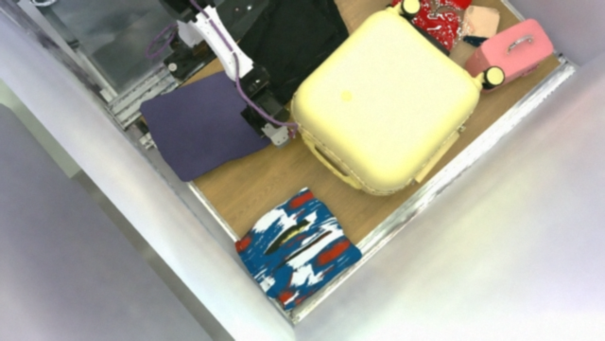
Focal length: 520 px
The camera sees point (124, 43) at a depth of 158 cm.
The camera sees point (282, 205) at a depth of 148 cm.
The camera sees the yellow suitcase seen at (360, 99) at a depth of 134 cm.
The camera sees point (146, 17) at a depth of 160 cm.
